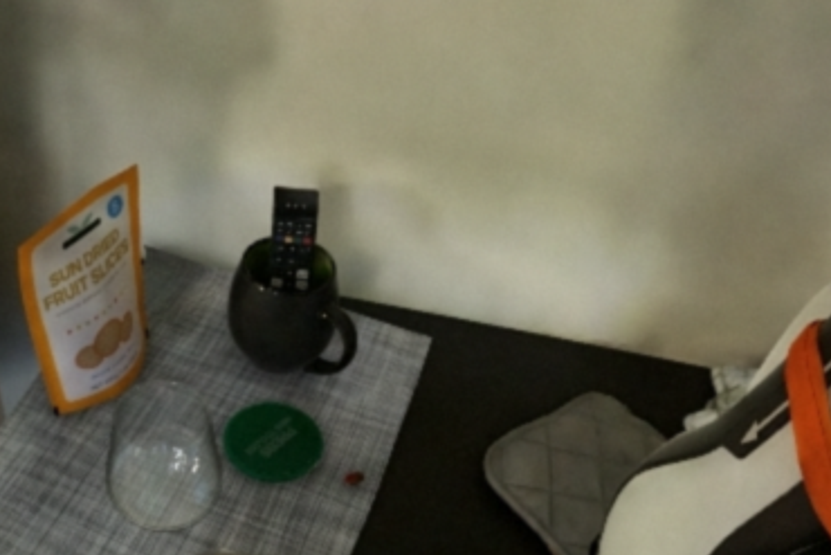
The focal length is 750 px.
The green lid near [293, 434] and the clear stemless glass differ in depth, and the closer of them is the clear stemless glass.
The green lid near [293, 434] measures 8.8 cm across.
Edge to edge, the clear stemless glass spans 8.1 cm.
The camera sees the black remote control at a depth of 66.0 cm.
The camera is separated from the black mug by 64.5 cm.
